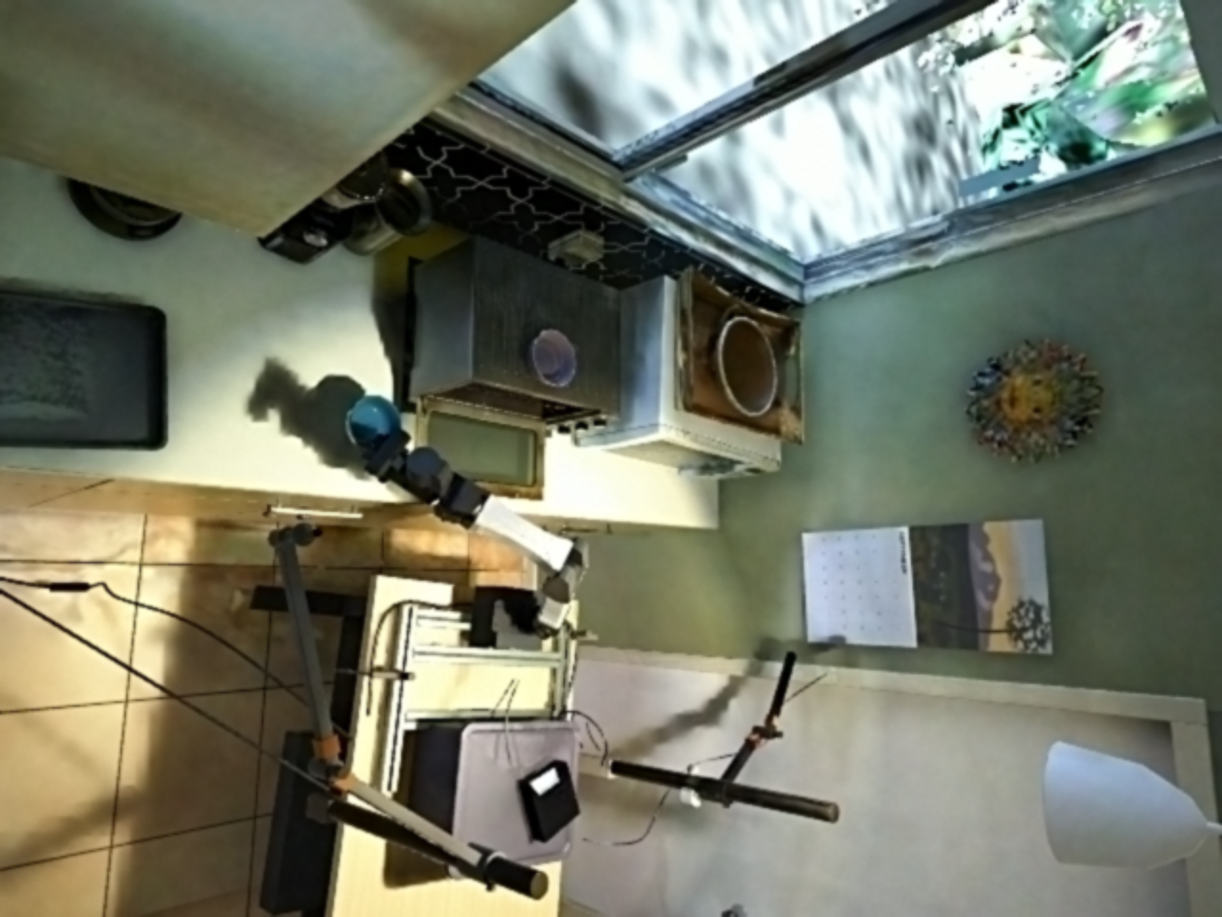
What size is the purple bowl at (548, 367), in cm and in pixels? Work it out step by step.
True size: about 10.9 cm
Edge pixels: (551, 330), (551, 383)
Apparent size = 383 - 330 = 53 px
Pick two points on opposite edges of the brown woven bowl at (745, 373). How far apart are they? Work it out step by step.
True size: about 25.5 cm
Edge pixels: (735, 317), (755, 416)
Apparent size = sqrt((755 - 735)^2 + (416 - 317)^2) = 101 px
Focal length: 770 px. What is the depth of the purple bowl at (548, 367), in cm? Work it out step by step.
Depth = focal length * true size / apparent size = 770 * 10.9 / 53 = 158.4 cm
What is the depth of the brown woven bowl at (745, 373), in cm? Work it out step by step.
Depth = focal length * true size / apparent size = 770 * 25.5 / 101 = 194.4 cm
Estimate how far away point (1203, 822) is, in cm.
86.5
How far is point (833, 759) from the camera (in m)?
2.062
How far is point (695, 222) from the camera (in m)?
1.913
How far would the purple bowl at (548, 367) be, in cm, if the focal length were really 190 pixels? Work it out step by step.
Depth = focal length * true size / apparent size = 190 * 10.9 / 53 = 39.1 cm
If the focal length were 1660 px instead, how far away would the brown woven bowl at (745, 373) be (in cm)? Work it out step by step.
Depth = focal length * true size / apparent size = 1660 * 25.5 / 101 = 419.1 cm
